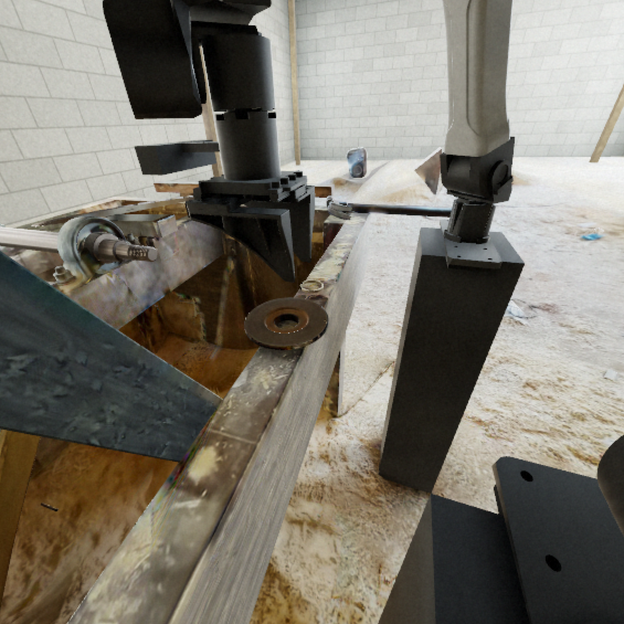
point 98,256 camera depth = 44 cm
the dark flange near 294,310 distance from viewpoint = 31 cm
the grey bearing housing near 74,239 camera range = 42 cm
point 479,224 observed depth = 45 cm
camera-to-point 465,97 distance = 34 cm
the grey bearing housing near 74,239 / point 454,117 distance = 56 cm
